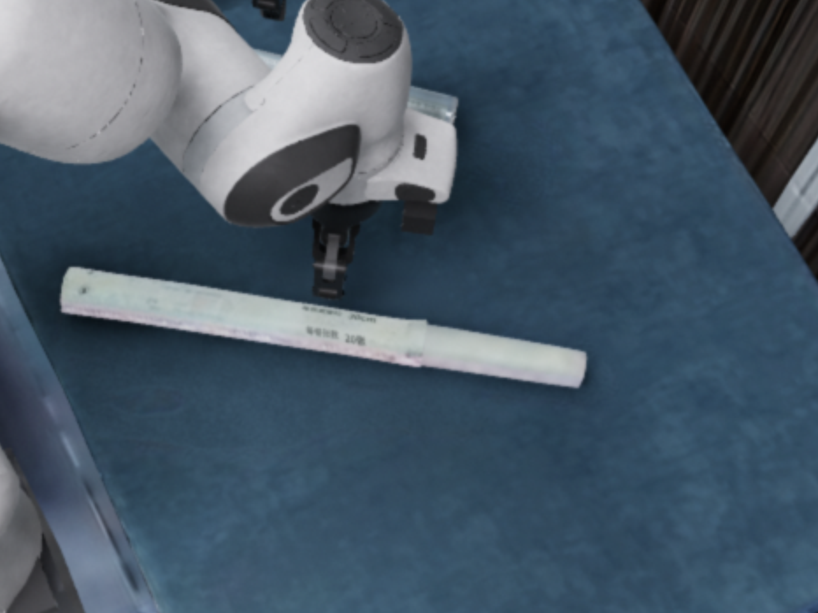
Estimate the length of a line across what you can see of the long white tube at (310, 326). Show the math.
Actual size ≈ 48.2 cm
Opposite edges: (61, 288), (586, 368)
Size in pixels = √((586 - 61)² + (368 - 288)²) = 531 px
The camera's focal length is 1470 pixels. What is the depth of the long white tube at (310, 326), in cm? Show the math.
Depth = focal length · actual size / size in pixels = 1470 · 48.2 / 531 = 133.4 cm
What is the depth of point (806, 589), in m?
1.372
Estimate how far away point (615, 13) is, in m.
1.593
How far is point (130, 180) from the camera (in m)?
1.414
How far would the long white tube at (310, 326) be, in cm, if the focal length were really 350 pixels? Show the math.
Depth = focal length · actual size / size in pixels = 350 · 48.2 / 531 = 31.8 cm
